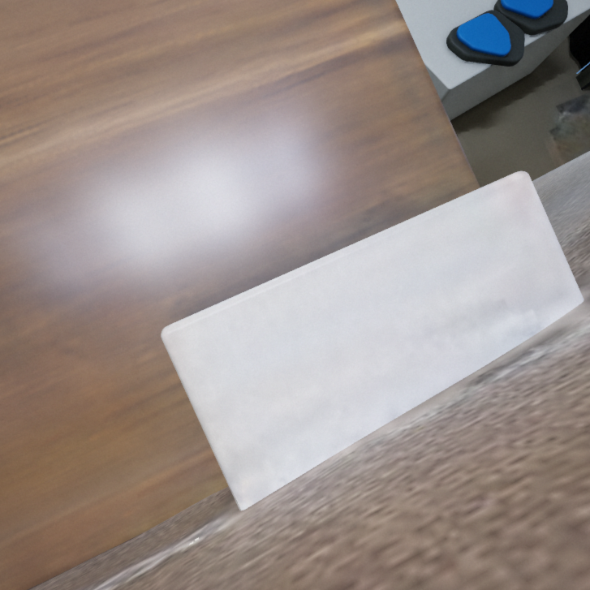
Estimate the camera's range to the spot at pixel 36,559. Roughly is fine. Answer: approx. 14 centimeters
Please tell me the depth of the spot at pixel 270,148 as seen from the camera. Roughly is fine. Answer: approx. 17 centimeters
Please tell me the depth of the spot at pixel 467,64 as seen from the camera. Roughly is fine. Answer: approx. 87 centimeters
the camera and the spot at pixel 548,321 less than 7 centimeters apart? Reply YES or NO. Answer: NO
closer to camera: the spot at pixel 148,15 or the spot at pixel 187,498? Answer: the spot at pixel 187,498
